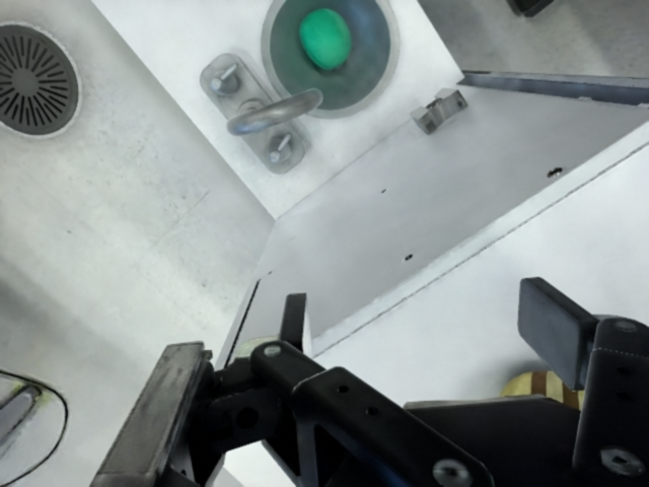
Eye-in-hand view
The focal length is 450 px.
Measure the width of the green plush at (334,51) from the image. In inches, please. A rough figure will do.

2

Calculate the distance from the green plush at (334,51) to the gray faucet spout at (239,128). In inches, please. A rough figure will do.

8

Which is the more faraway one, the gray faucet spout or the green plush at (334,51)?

green plush

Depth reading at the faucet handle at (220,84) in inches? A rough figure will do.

20

